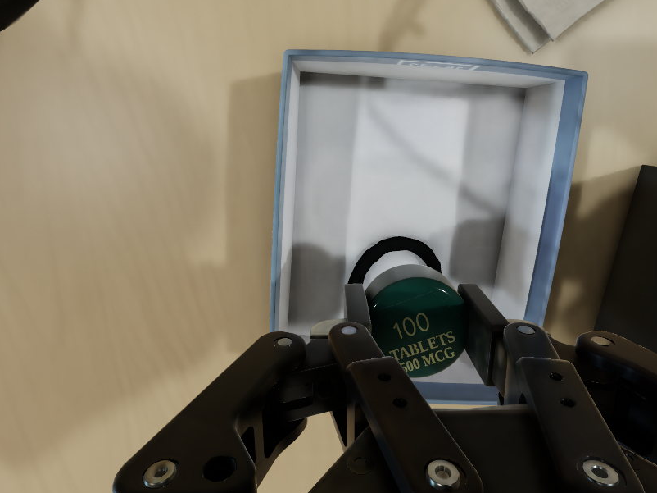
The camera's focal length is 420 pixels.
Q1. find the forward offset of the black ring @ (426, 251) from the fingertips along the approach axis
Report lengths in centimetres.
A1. 6.7

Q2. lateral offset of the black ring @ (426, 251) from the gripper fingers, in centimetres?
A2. right 2.2

